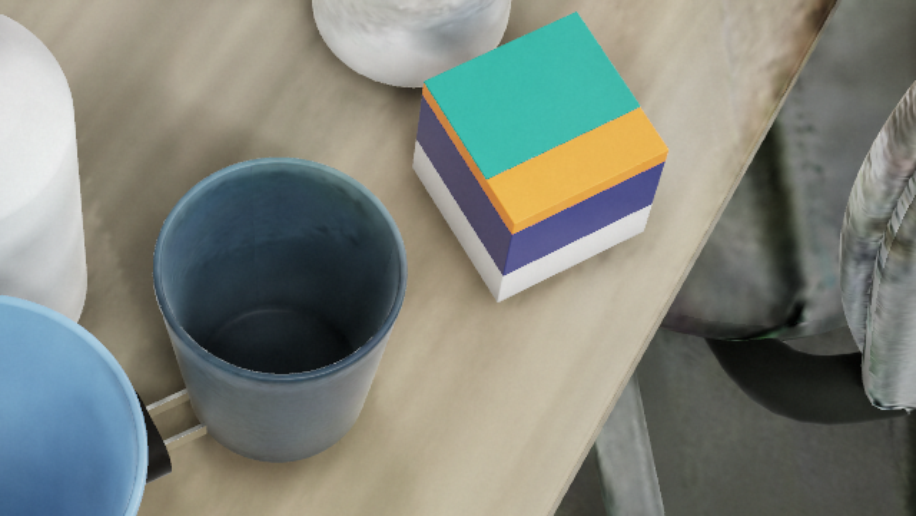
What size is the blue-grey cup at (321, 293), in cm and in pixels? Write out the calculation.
Actual size ≈ 7.1 cm
Endpoints: (171, 343), (407, 266)
Size in pixels = √((407 − 171)² + (343 − 266)²) = 248 px
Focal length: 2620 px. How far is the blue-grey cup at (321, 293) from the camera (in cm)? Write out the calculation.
Depth = focal length × actual size ÷ size in pixels = 2620 × 7.1 ÷ 248 = 75.0 cm
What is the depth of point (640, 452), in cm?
145.2
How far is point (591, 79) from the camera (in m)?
0.819
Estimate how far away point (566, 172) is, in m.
0.804
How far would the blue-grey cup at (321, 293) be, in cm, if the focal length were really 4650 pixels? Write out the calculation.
Depth = focal length × actual size ÷ size in pixels = 4650 × 7.1 ÷ 248 = 133.1 cm
